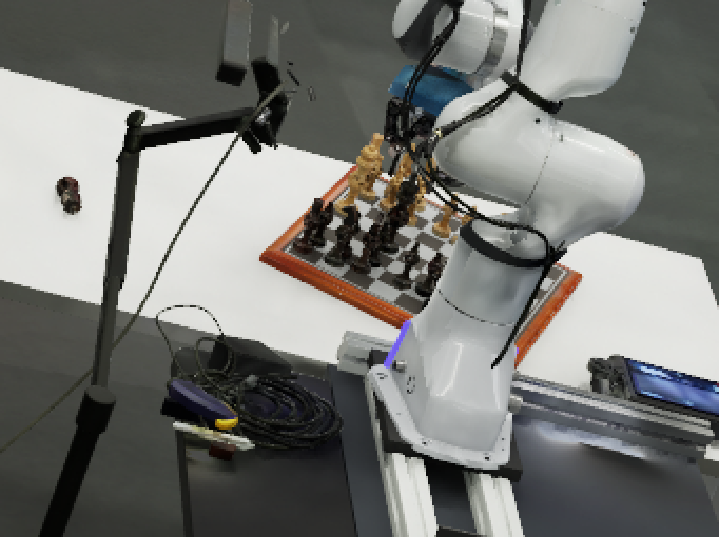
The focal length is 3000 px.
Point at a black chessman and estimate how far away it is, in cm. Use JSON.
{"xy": [372, 241], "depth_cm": 403.4}
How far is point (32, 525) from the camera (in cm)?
462.9
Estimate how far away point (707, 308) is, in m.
4.37
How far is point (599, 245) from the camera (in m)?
4.43
